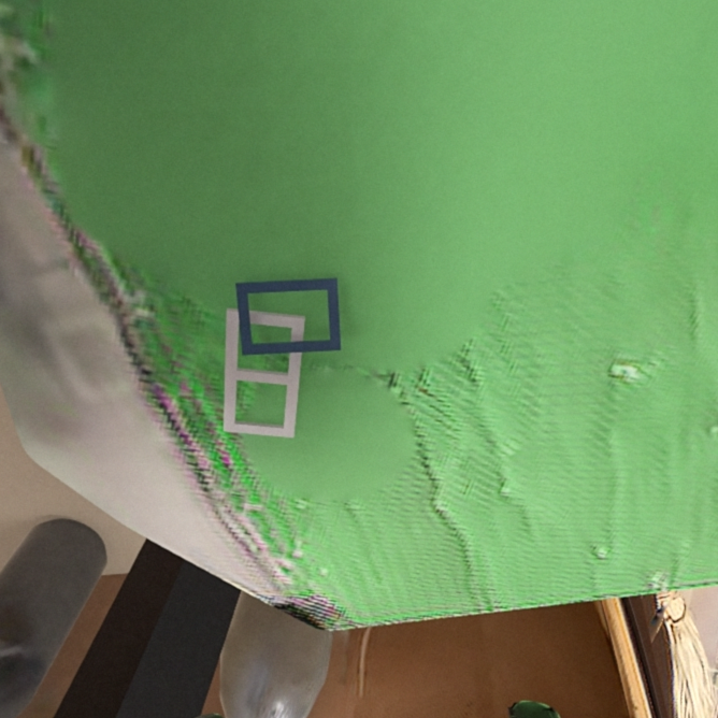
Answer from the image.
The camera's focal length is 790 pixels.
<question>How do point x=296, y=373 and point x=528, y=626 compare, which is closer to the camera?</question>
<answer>point x=296, y=373</answer>
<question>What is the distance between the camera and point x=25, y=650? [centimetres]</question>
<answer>~68.6 cm</answer>
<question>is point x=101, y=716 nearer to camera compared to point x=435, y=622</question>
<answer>yes</answer>
